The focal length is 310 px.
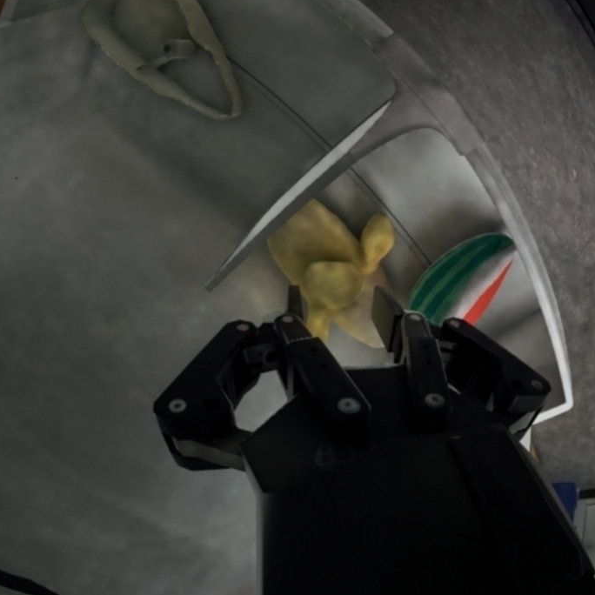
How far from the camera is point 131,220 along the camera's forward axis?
0.177 metres

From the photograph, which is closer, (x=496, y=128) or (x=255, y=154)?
(x=255, y=154)

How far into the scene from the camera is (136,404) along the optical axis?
0.481ft

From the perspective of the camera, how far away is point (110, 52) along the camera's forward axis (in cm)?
13.3

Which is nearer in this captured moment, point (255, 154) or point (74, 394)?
point (74, 394)

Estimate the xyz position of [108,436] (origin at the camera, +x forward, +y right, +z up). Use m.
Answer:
(0.131, -0.101, -0.074)

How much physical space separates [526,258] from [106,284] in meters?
0.206

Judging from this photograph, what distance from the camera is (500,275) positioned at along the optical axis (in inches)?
5.92

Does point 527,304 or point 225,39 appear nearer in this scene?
point 225,39

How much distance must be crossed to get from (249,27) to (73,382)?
0.224 meters

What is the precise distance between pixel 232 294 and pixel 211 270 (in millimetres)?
22

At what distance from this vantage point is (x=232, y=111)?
162 millimetres

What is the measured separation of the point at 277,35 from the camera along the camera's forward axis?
13.0cm

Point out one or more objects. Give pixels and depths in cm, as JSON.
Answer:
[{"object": "hollow pointed oval shell", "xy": [116, 21], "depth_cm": 12.8}]

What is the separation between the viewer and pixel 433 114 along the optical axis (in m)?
0.069

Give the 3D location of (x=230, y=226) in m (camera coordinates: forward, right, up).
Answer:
(0.224, -0.051, 0.054)

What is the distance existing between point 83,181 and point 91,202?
0.74 inches

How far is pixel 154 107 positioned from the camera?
0.184 m
